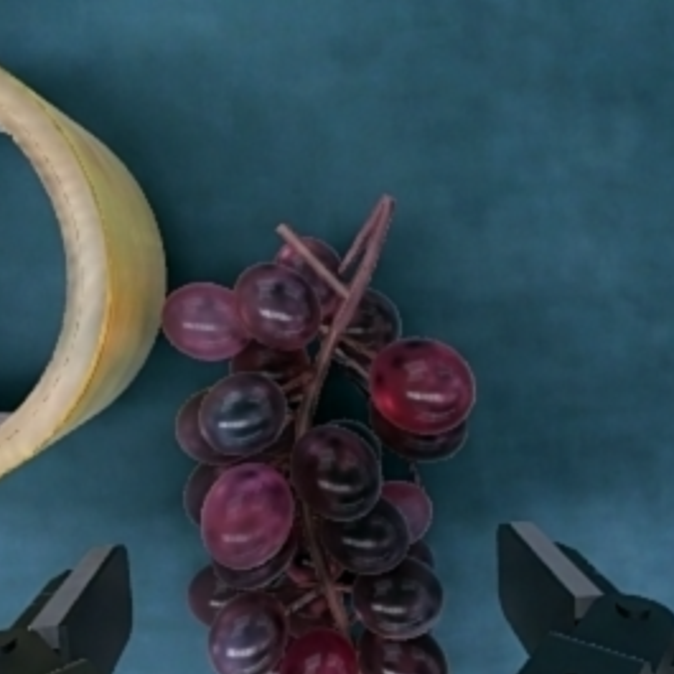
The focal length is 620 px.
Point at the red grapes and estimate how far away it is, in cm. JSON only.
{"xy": [410, 398], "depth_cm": 12.0}
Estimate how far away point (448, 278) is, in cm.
16.9
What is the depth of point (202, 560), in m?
0.178
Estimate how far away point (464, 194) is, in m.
0.167
